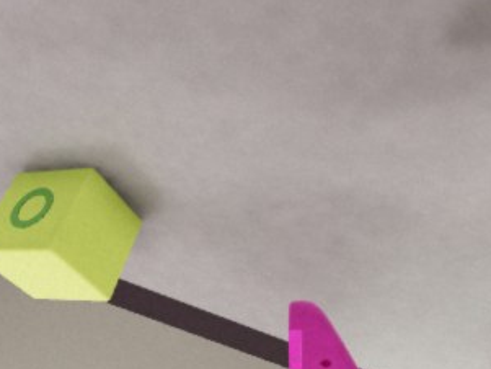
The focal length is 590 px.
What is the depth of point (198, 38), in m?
0.127
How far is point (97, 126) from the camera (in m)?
0.161
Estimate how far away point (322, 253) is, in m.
0.191
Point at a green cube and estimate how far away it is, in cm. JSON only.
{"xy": [59, 253], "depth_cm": 16.1}
